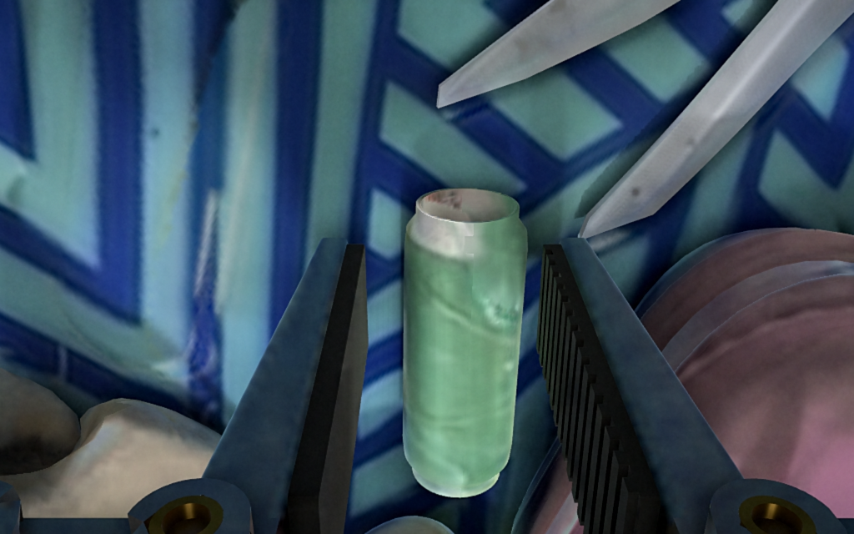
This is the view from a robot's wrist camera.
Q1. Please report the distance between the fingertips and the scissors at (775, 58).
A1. 7.0 cm.

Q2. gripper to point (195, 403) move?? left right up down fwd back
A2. Left 5.1 cm, down 2.9 cm and forward 1.0 cm.

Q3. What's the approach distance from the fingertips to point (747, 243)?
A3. 0.6 cm.

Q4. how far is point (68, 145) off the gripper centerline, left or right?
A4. Left 6.6 cm.

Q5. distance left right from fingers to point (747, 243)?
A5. Right 5.2 cm.

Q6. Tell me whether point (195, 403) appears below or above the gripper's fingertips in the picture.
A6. Below.

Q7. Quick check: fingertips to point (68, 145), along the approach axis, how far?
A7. 0.9 cm.

